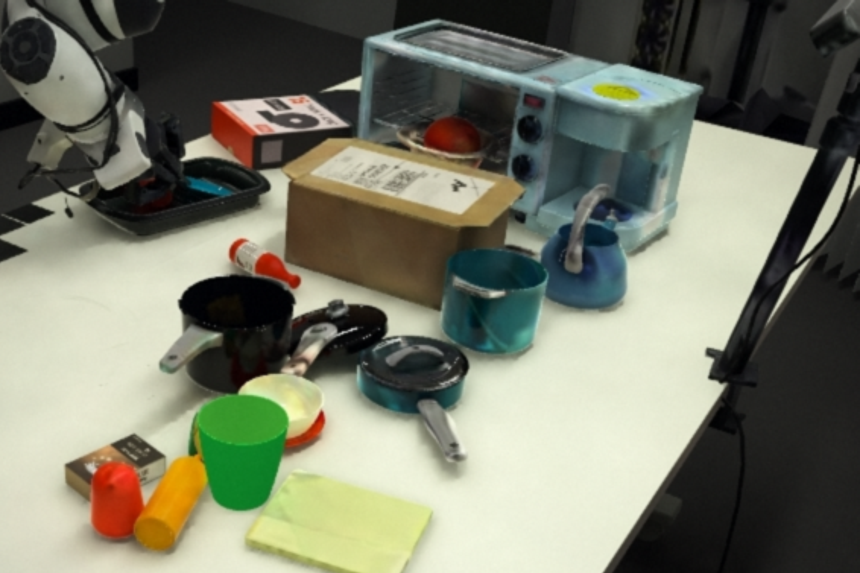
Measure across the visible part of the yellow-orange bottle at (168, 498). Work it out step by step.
Actual size: about 3.5 cm
Opposite edges: (155, 490), (191, 512)
Size in the image = sqrt((191 - 155)^2 + (512 - 490)^2) = 42 px
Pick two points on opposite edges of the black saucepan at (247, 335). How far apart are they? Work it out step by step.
Actual size: about 11.4 cm
Opposite edges: (180, 316), (290, 348)
Size in the image = sqrt((290 - 180)^2 + (348 - 316)^2) = 115 px
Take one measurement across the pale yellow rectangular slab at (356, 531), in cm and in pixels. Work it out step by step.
Actual size: about 13.4 cm
Opposite edges: (267, 504), (414, 550)
Size in the image = sqrt((414 - 267)^2 + (550 - 504)^2) = 154 px
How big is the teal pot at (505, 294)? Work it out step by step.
Actual size: about 11.0 cm
Opposite edges: (443, 292), (542, 304)
Size in the image = sqrt((542 - 443)^2 + (304 - 292)^2) = 100 px
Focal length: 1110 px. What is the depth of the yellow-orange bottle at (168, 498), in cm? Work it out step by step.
Distance from the camera = focal length * actual size / size in the image = 1110 * 3.5 / 42 = 92.5 cm
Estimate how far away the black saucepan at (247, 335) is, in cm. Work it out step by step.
Distance from the camera = focal length * actual size / size in the image = 1110 * 11.4 / 115 = 110.0 cm
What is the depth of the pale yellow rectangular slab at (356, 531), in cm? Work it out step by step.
Distance from the camera = focal length * actual size / size in the image = 1110 * 13.4 / 154 = 96.6 cm
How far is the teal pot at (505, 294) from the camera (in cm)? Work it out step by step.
Distance from the camera = focal length * actual size / size in the image = 1110 * 11.0 / 100 = 122.1 cm
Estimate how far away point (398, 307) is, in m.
1.314
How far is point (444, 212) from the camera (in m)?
1.280
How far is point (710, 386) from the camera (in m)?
1.214
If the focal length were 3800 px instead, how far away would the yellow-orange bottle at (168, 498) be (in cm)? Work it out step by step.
Distance from the camera = focal length * actual size / size in the image = 3800 * 3.5 / 42 = 316.7 cm
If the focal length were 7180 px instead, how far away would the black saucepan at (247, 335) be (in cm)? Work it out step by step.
Distance from the camera = focal length * actual size / size in the image = 7180 * 11.4 / 115 = 711.8 cm
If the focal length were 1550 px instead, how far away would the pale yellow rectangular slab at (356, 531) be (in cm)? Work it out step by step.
Distance from the camera = focal length * actual size / size in the image = 1550 * 13.4 / 154 = 134.9 cm
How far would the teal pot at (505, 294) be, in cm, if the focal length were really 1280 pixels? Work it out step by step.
Distance from the camera = focal length * actual size / size in the image = 1280 * 11.0 / 100 = 140.8 cm
